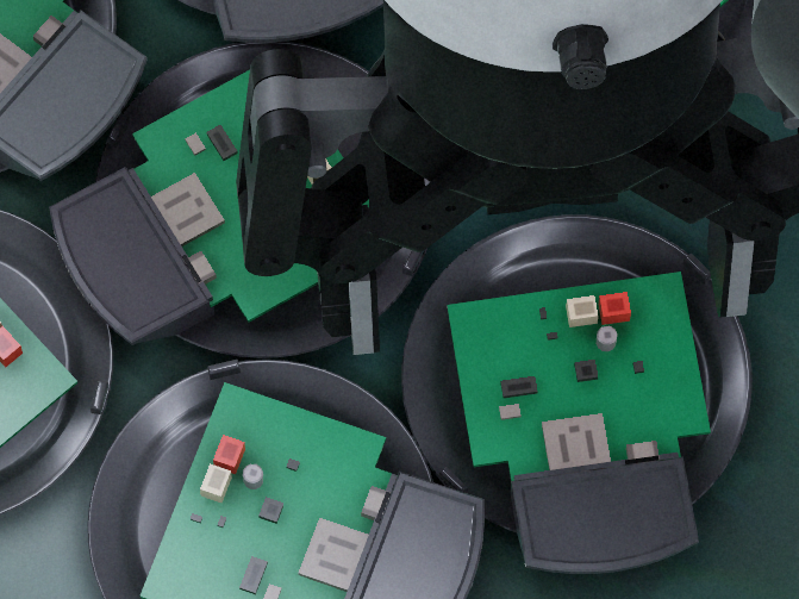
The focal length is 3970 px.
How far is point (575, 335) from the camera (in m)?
1.010
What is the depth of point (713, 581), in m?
1.003
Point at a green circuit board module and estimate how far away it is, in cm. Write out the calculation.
Location: (615, 324)
Edge pixels: (410, 326), (732, 458)
Size in pixels = √((732 − 410)² + (458 − 326)²) = 348 px
Physical size ≈ 8.9 cm
Depth = focal length × physical size / size in pixels = 3970 × 8.9 / 348 = 101.5 cm
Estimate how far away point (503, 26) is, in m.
0.825
